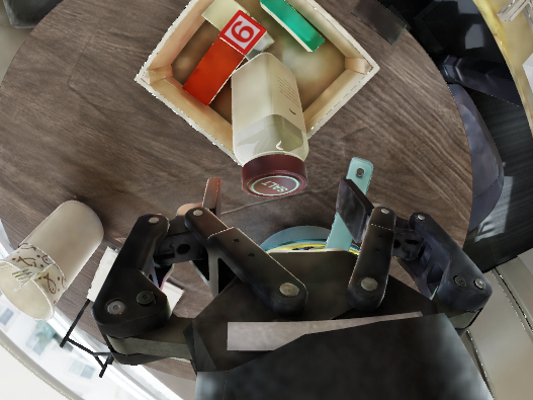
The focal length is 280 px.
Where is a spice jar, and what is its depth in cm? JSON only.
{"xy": [275, 108], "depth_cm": 17.5}
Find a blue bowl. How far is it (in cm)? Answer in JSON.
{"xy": [296, 235], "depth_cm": 26.2}
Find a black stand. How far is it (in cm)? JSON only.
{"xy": [97, 358], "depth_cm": 39.4}
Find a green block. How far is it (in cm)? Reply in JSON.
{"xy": [277, 3], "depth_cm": 18.1}
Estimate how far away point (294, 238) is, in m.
0.251
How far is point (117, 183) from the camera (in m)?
0.325
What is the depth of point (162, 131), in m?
0.285
